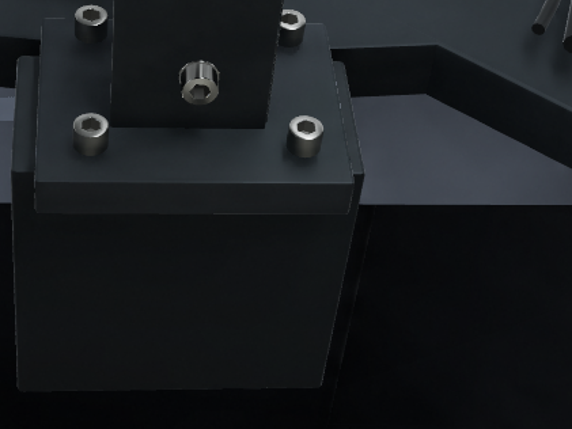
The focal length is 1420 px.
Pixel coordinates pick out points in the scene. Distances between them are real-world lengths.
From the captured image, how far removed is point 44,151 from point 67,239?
0.04m

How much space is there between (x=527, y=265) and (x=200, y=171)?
20.5 centimetres

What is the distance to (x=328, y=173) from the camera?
337 millimetres

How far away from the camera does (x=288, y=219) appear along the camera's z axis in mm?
363

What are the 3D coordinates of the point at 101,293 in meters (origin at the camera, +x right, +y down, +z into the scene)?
(-0.049, 0.021, 0.378)

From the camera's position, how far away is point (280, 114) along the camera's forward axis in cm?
34.9

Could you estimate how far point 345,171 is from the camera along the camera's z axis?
1.108 feet

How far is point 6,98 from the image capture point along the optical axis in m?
0.41

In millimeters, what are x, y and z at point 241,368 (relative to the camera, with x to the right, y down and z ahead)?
(-13, 43, 407)

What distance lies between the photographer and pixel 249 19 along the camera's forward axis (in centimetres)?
31.9

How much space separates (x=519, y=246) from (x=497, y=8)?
125 mm

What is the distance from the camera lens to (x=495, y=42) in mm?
390

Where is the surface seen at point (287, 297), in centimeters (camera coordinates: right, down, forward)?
(0.0, 2.2, 38.6)

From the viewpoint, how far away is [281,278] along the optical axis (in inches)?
14.97

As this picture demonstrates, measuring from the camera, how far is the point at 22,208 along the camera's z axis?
13.81 inches
